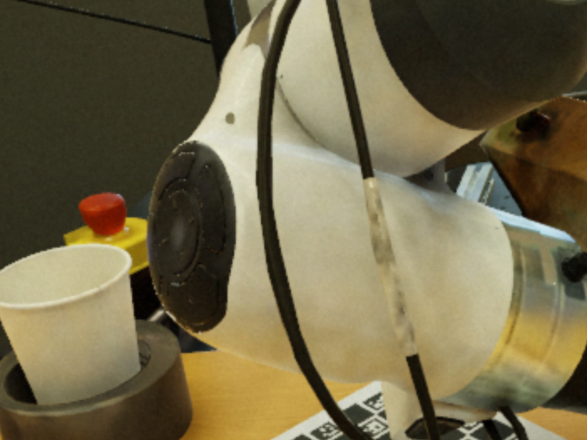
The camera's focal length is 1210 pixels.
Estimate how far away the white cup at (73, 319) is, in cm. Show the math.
Physical size ≈ 7.6 cm
Endpoints: (15, 349), (130, 292)
Size in pixels = √((130 − 15)² + (349 − 292)²) = 128 px
Depth = focal length × physical size / size in pixels = 1210 × 7.6 / 128 = 71.8 cm
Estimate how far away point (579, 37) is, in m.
0.439
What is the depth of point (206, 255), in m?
0.439
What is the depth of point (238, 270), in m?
0.434
